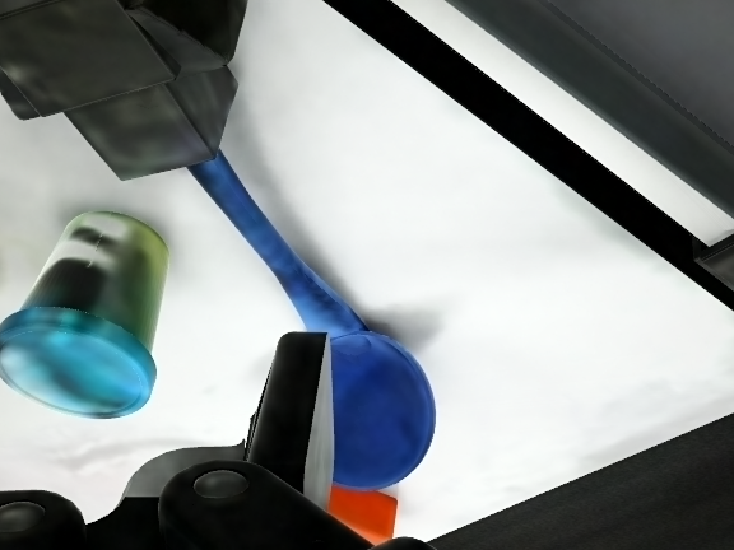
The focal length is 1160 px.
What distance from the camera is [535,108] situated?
449 mm

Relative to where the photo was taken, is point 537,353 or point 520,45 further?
point 537,353

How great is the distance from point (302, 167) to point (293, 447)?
0.388m

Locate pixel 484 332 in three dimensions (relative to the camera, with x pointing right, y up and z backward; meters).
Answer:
(0.059, -0.029, -0.578)

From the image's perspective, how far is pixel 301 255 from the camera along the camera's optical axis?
551 millimetres

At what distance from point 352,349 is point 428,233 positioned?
3.73 inches

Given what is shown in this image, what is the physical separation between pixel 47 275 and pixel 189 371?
0.456 ft

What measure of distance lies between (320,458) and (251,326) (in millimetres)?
465

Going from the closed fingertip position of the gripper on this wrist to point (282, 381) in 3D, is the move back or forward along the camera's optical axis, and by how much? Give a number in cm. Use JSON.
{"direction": "back", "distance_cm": 3.0}

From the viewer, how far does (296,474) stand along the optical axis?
0.392ft

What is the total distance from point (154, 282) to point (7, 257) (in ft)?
0.314

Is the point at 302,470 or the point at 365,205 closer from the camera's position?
the point at 302,470

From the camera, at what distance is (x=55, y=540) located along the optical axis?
0.339ft

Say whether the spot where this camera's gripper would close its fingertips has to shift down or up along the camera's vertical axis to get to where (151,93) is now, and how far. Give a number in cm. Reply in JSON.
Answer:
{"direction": "up", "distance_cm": 7.8}

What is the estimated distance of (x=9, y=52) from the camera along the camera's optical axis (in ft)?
1.356

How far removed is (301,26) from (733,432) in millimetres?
1646

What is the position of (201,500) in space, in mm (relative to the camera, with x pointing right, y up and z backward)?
(-15, -21, -109)

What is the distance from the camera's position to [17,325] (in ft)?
1.617

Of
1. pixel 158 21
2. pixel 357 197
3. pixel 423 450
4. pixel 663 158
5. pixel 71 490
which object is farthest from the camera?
pixel 71 490

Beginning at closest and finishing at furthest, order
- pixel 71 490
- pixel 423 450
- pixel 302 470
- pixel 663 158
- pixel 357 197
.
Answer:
1. pixel 302 470
2. pixel 663 158
3. pixel 357 197
4. pixel 423 450
5. pixel 71 490

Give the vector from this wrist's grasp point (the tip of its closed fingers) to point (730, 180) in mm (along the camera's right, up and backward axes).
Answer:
(102, 49, -275)

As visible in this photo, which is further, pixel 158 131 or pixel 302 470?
pixel 158 131

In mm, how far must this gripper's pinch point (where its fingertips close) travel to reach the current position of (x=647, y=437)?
481

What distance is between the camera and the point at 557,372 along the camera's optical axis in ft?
1.951

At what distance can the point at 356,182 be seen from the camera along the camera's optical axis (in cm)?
50.8

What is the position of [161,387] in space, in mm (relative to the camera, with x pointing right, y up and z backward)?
(-116, -64, -657)

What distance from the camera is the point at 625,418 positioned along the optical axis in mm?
618
